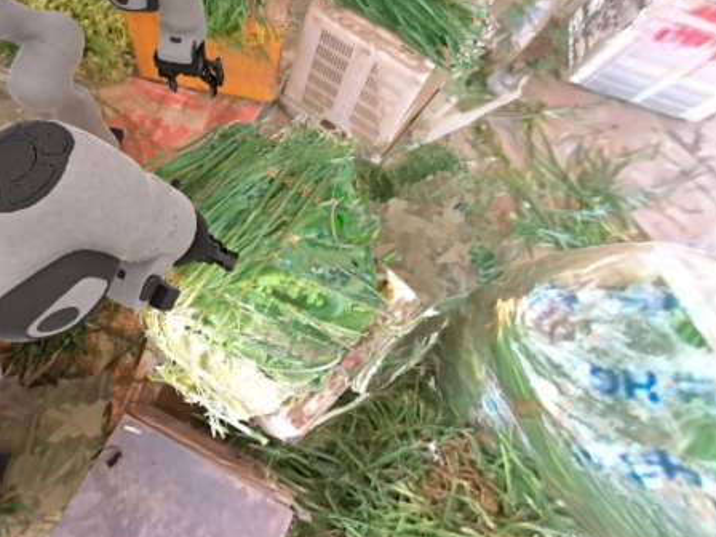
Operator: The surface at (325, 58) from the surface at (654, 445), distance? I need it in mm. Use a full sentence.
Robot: distance from the surface at (325, 58) to the surface at (654, 445) is roughly 1098 mm
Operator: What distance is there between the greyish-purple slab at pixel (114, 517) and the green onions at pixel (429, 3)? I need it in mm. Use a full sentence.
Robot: The direct distance between the greyish-purple slab at pixel (114, 517) and the green onions at pixel (429, 3) works out to 1380 mm.
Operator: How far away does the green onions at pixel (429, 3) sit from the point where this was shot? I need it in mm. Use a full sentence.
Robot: The green onions at pixel (429, 3) sits 1048 mm from the camera.
